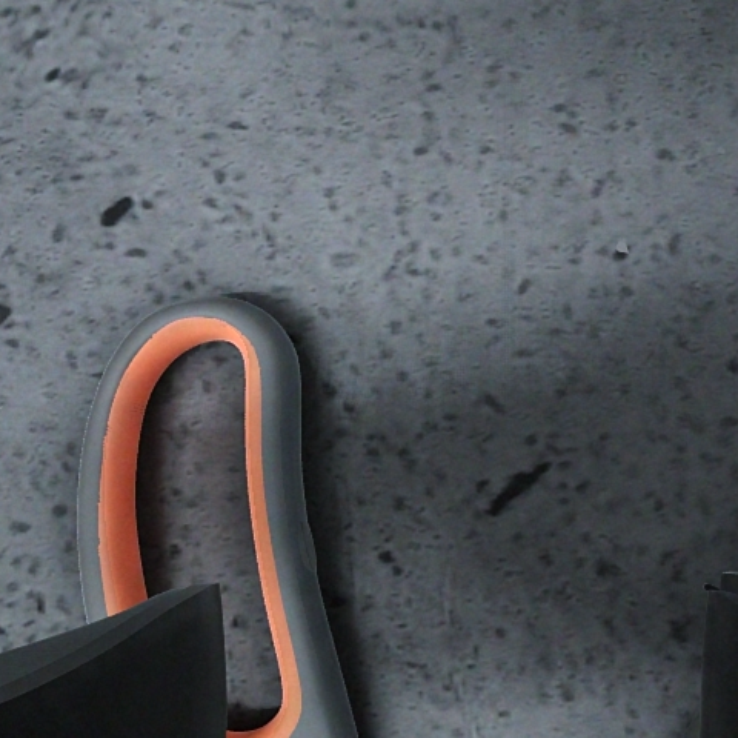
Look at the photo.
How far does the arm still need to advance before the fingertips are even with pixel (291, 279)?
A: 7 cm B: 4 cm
A
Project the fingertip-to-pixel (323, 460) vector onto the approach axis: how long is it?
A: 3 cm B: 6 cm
B
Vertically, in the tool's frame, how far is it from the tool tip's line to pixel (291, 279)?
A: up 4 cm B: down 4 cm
A
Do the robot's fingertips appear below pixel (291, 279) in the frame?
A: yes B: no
A
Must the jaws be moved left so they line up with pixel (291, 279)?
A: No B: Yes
B
